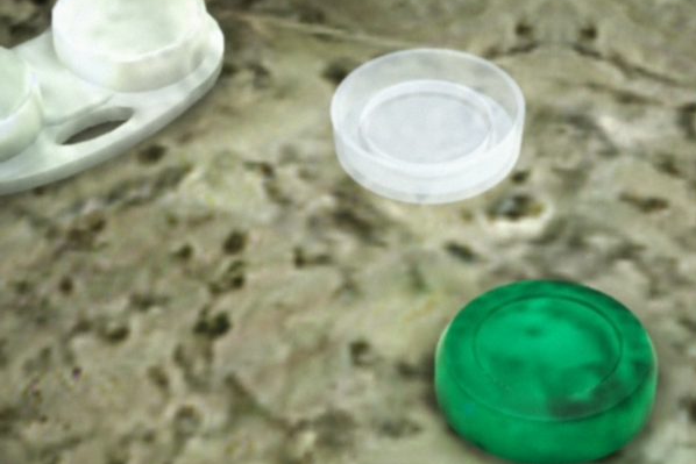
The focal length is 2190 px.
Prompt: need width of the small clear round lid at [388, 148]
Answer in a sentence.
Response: The real width of the small clear round lid at [388, 148] is roughly 0.031 m.

